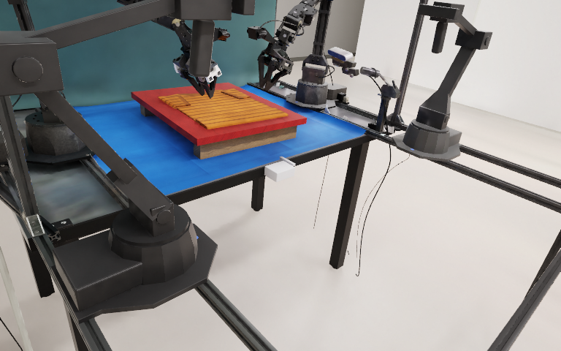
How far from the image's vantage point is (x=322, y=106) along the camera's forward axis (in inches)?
58.37

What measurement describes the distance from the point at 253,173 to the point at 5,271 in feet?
1.86

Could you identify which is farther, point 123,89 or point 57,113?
point 123,89

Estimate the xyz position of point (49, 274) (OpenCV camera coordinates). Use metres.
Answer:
(-0.897, 0.384, 1.443)

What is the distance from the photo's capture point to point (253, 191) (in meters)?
2.11

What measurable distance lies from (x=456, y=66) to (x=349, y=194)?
2.129 ft

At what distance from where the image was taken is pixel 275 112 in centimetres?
118.5

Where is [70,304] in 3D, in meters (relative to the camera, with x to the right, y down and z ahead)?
(-0.295, 0.181, 0.522)

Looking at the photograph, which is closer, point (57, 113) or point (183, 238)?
point (57, 113)

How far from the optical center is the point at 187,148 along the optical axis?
1.09 meters

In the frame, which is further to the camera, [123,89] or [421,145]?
[123,89]

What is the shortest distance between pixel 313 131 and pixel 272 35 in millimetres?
726

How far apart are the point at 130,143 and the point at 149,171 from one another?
0.626ft

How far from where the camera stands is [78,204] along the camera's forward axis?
31.11 inches

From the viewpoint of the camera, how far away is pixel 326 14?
1.41 meters

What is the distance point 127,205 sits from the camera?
766 millimetres

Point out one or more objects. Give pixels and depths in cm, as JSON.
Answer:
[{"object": "polo shirt", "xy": [233, 112], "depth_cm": 116.2}, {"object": "board", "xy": [217, 143], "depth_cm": 103.9}]

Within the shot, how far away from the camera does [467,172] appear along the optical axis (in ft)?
3.59
